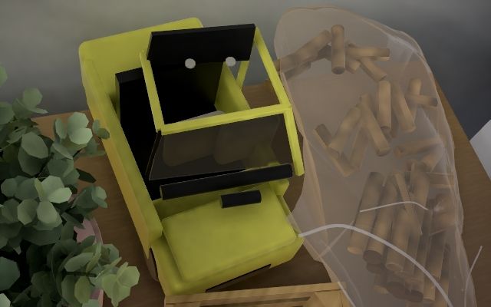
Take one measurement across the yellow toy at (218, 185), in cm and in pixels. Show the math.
Real span ≈ 16.1 cm
Endpoints: (157, 25), (253, 275)
Span in pixels = sqrt((253 - 157)^2 + (275 - 25)^2) = 268 px
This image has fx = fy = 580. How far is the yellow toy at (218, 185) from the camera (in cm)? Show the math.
Distance = focal length * real span / span in pixels = 580 * 16.1 / 268 = 34.8 cm
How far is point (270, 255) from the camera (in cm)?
35.3
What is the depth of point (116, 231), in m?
0.399
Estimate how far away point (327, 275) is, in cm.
40.9
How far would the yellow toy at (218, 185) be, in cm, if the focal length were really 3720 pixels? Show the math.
Distance = focal length * real span / span in pixels = 3720 * 16.1 / 268 = 223.5 cm
